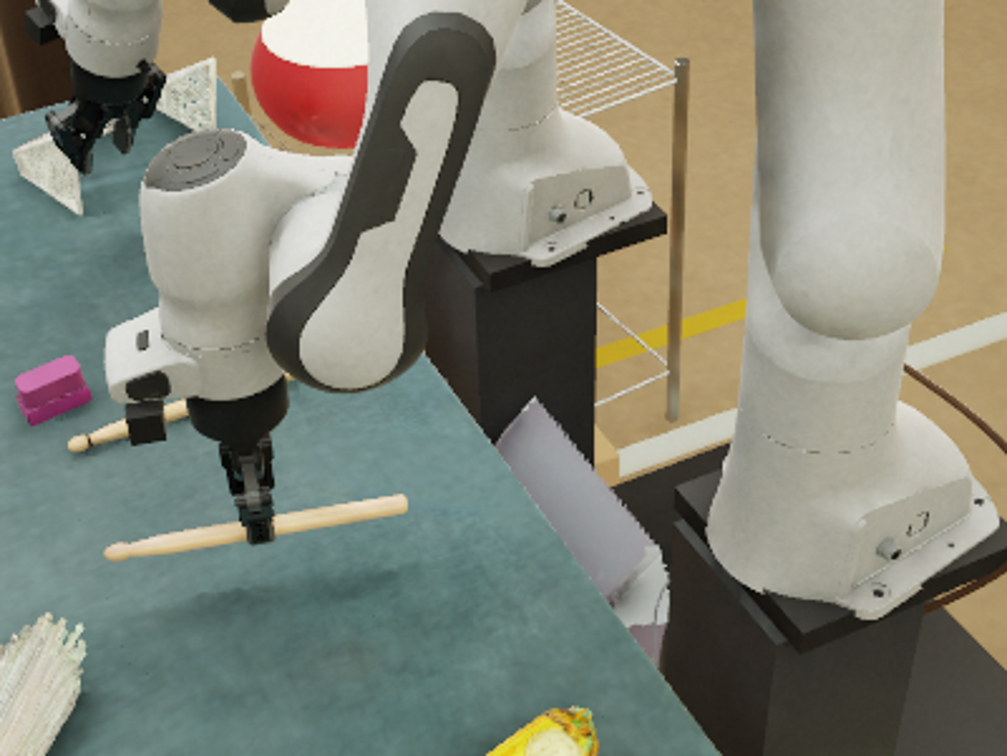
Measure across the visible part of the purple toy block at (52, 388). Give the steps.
Physical size ≈ 6.6 cm
Opposite edges: (17, 405), (82, 376)
Apparent size = √((82 - 17)² + (405 - 376)²) = 71 px
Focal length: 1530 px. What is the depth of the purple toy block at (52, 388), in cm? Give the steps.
Distance = focal length · physical size / apparent size = 1530 · 6.6 / 71 = 142.2 cm
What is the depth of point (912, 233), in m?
0.892
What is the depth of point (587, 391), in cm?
166.9
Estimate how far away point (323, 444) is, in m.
1.356
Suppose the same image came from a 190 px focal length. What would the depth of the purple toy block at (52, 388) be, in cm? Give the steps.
Distance = focal length · physical size / apparent size = 190 · 6.6 / 71 = 17.7 cm
